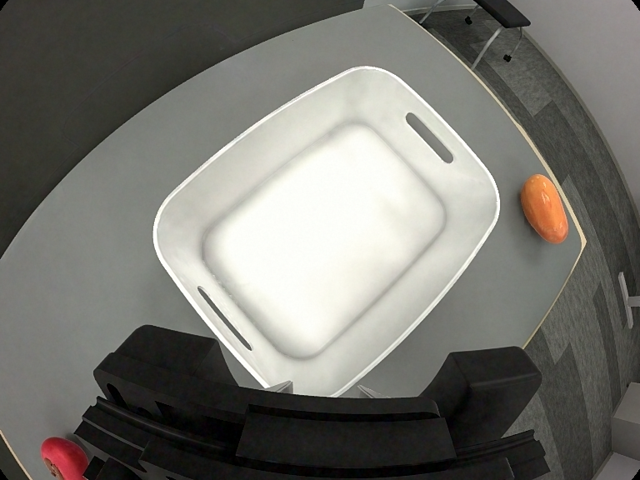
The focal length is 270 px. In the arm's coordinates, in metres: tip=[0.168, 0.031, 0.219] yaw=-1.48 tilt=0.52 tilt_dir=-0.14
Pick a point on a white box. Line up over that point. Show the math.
White box: at (365, 210)
Spot straight below the gripper: (309, 343)
Offset right in the image ≈ 0.053 m
Offset up in the image ≈ 0.148 m
Image right, in the arm's axes = (cos(yaw), sin(yaw)) = (cos(-1.48), sin(-1.48)) = (0.091, -0.996)
Image up, in the arm's axes = (-sin(yaw), cos(yaw)) = (0.996, 0.091)
Move = offset right × image right + offset up × image up = 0.053 × (0.091, -0.996) + 0.148 × (0.996, 0.091) = (0.152, -0.039) m
Goal = tip + move = (0.168, 0.031) + (0.152, -0.039) = (0.320, -0.008) m
Distance to move = √(0.152² + (-0.039)²) = 0.157 m
Lined up already (within 0.02 m)? 0.157 ≥ 0.02, so no
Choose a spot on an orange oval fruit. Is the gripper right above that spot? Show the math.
Orange oval fruit: at (534, 195)
Spot straight below the gripper: (309, 343)
Offset right in the image ≈ 0.290 m
Offset up in the image ≈ 0.188 m
Image right, in the arm's axes = (cos(yaw), sin(yaw)) = (cos(-1.48), sin(-1.48)) = (0.091, -0.996)
Image up, in the arm's axes = (-sin(yaw), cos(yaw)) = (0.996, 0.091)
Move = offset right × image right + offset up × image up = 0.290 × (0.091, -0.996) + 0.188 × (0.996, 0.091) = (0.214, -0.272) m
Goal = tip + move = (0.168, 0.031) + (0.214, -0.272) = (0.382, -0.241) m
Distance to move = √(0.214² + (-0.272)²) = 0.346 m
Lined up (within 0.02 m)? 0.346 ≥ 0.02, so no
